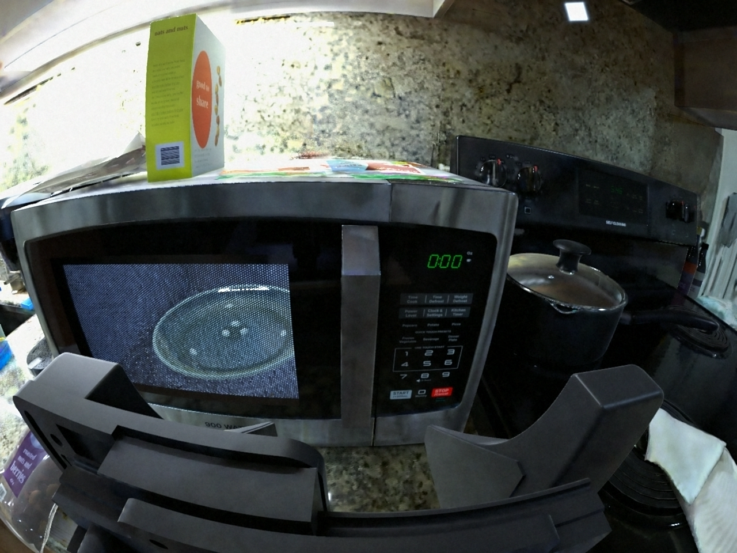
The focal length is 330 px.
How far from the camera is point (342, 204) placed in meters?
0.213

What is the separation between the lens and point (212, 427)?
28.8 centimetres

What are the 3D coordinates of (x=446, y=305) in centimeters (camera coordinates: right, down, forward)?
(6.2, 2.3, 25.3)

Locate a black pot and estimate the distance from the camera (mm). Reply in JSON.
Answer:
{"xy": [556, 345], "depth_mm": 358}

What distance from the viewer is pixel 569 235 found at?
56.5cm

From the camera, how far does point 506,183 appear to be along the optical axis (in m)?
0.514

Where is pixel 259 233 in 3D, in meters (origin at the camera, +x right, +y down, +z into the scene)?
(-0.075, -0.030, 0.217)

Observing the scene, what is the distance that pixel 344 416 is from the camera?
0.244 m

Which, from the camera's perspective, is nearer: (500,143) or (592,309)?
(592,309)

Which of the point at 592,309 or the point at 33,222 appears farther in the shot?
the point at 592,309

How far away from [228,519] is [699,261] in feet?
3.893

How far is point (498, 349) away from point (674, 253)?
2.192 feet

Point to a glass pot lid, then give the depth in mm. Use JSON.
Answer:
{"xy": [596, 292], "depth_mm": 355}

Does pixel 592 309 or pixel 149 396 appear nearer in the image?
pixel 149 396

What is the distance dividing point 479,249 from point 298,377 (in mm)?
183

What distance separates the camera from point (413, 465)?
1.041 ft

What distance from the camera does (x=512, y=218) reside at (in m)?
0.228

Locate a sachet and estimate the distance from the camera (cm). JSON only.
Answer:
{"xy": [261, 169], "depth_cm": 27.8}

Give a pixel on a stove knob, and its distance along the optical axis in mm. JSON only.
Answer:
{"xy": [527, 179], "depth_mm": 505}

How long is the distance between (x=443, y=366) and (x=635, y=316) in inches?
13.21

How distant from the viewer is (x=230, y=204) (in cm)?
20.6
